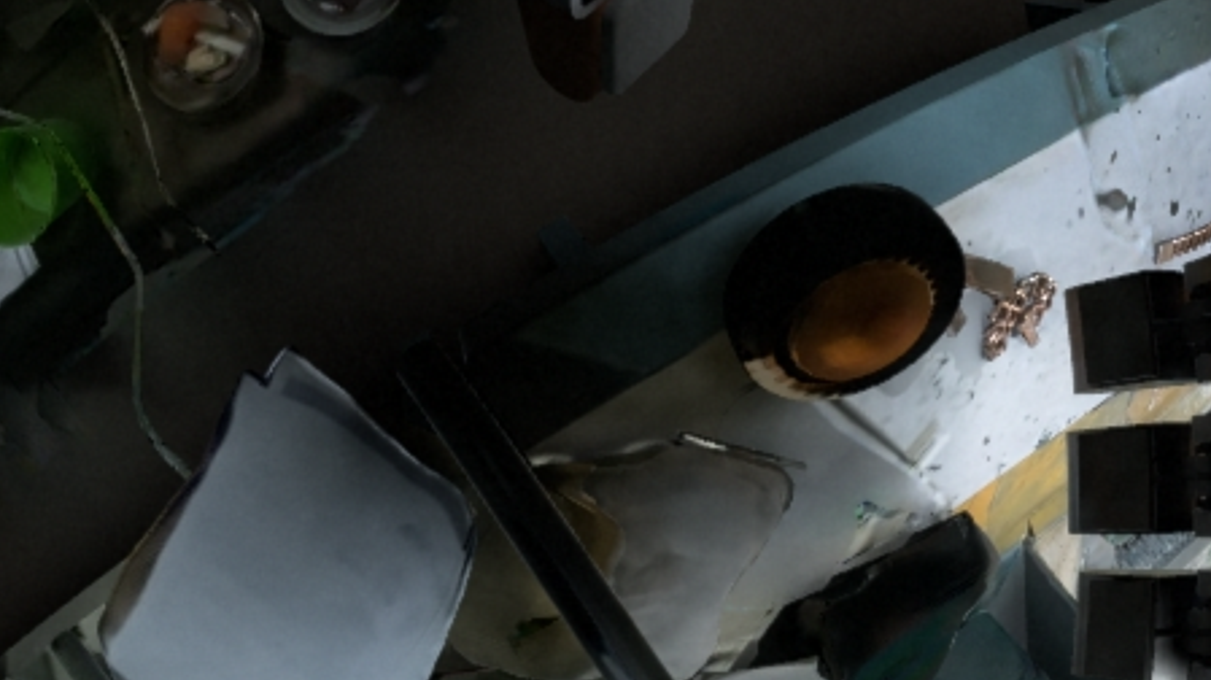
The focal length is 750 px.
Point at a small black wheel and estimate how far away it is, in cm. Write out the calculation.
Pixel: (842, 290)
Edge pixels: (731, 346), (954, 234)
Span in pixels = sqrt((954 - 731)**2 + (346 - 234)**2) = 250 px
True span ~ 7.0 cm
Distance = focal length * true span / span in pixels = 750 * 7.0 / 250 = 21.0 cm
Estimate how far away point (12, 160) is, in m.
0.39
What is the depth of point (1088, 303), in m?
0.17
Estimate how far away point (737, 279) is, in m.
0.20
